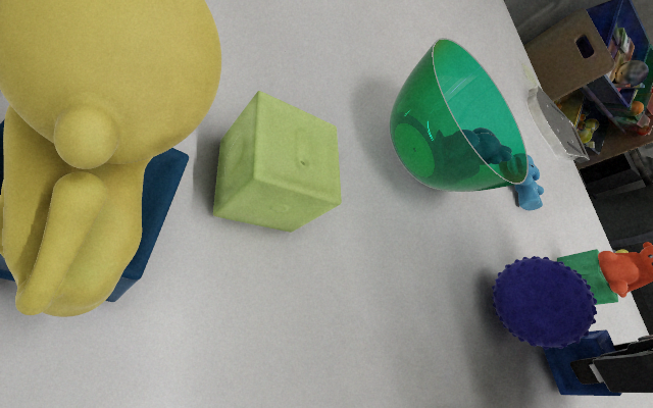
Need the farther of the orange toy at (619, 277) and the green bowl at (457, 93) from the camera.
The orange toy
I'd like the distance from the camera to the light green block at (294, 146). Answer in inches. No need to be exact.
Approx. 7 inches
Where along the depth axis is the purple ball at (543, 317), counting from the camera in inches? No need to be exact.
Approx. 11 inches
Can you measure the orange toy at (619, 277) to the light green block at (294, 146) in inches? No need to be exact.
Approx. 20 inches
